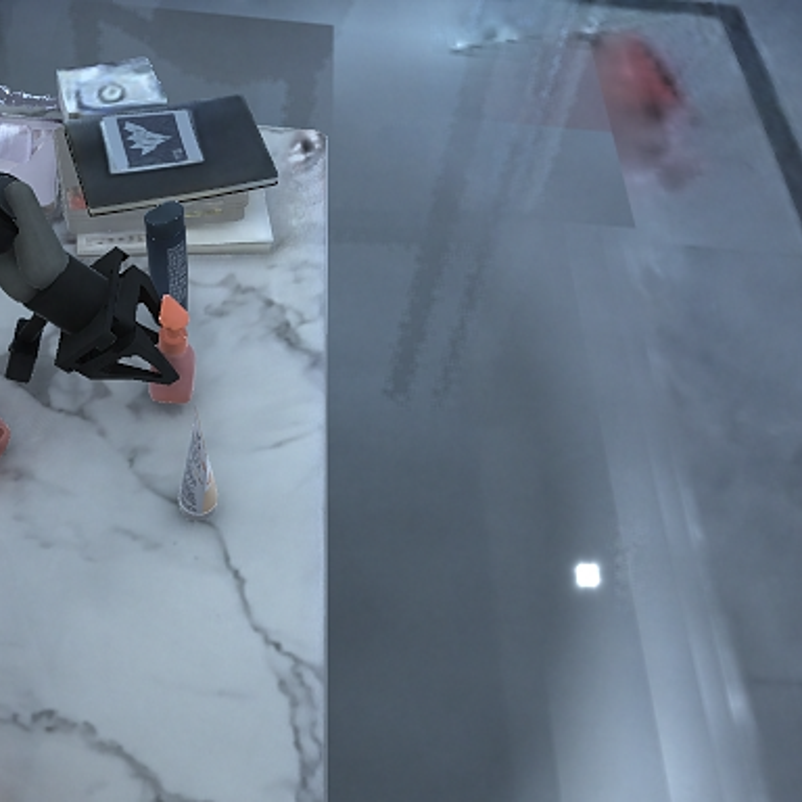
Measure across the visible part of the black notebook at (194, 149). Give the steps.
Real size ≈ 19.8 cm
Opposite edges: (75, 169), (262, 139)
Size in pixels = sqrt((262 - 75)^2 + (169 - 139)^2) = 189 px
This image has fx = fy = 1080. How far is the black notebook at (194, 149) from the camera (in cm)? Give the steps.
Distance from the camera = focal length * real size / size in pixels = 1080 * 19.8 / 189 = 113.1 cm
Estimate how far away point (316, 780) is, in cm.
79.2
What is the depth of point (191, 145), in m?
1.13
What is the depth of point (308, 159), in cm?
122.7
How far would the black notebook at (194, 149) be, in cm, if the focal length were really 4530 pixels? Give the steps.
Distance from the camera = focal length * real size / size in pixels = 4530 * 19.8 / 189 = 474.6 cm
